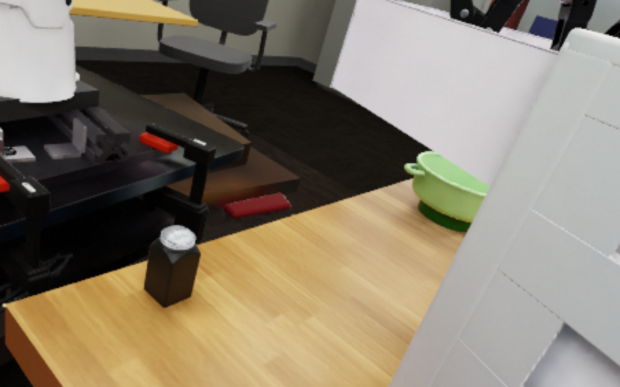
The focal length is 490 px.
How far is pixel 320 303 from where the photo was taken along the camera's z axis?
50.4 centimetres

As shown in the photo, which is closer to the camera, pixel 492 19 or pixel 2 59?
pixel 492 19

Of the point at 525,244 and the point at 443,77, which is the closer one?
the point at 525,244

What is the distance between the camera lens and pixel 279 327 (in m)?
0.452

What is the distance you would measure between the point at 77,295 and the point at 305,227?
310mm

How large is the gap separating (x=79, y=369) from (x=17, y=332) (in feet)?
0.233

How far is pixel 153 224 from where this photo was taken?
0.707 meters

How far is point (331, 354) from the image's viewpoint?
441 mm

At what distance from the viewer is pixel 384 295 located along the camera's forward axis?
0.553 meters

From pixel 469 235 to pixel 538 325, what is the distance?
2.10 inches

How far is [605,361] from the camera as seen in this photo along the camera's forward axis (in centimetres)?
21.7

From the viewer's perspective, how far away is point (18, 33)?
532 mm

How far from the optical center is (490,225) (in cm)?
25.0

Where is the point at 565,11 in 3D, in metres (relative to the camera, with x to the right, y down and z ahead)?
(0.155, -0.111, 0.320)

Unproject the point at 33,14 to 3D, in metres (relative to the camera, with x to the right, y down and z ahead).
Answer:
(-0.312, -0.203, 0.531)

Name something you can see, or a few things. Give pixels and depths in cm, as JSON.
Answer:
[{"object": "black bottle", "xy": [165, 283], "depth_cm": 41.6}]

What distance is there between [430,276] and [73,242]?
46.1 centimetres

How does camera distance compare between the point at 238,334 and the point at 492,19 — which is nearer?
the point at 492,19
